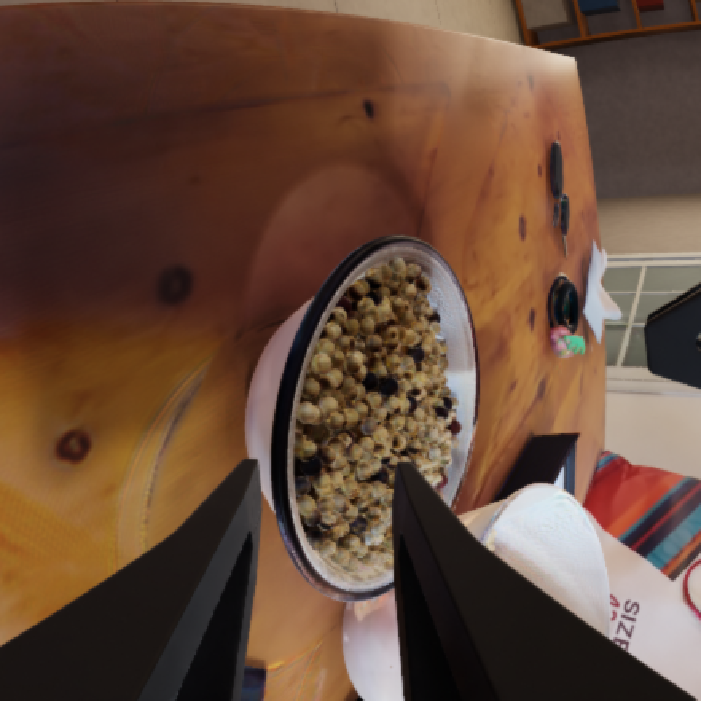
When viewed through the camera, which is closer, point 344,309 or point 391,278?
point 344,309

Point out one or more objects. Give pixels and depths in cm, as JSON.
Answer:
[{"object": "white folded napkin", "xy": [601, 300], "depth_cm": 60.4}]

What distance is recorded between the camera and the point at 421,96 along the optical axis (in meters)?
0.252

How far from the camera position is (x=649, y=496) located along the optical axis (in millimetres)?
673

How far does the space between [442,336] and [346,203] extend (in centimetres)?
6.5

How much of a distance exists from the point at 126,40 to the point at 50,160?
0.138ft

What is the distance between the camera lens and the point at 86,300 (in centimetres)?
12.3

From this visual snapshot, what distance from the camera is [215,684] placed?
0.081 m

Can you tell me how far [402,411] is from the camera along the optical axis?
16.9 centimetres

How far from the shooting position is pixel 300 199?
185 millimetres

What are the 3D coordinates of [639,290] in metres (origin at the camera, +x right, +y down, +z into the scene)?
(1.008, -0.180, 1.688)

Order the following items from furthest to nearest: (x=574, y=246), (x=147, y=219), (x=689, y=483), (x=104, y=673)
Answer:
(x=689, y=483), (x=574, y=246), (x=147, y=219), (x=104, y=673)

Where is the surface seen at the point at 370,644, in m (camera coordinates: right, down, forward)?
(0.009, 0.120, 0.198)

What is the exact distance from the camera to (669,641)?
497mm

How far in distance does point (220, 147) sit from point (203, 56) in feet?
0.097

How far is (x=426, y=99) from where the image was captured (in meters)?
0.256

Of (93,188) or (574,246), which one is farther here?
(574,246)

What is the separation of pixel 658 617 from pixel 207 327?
0.647 m
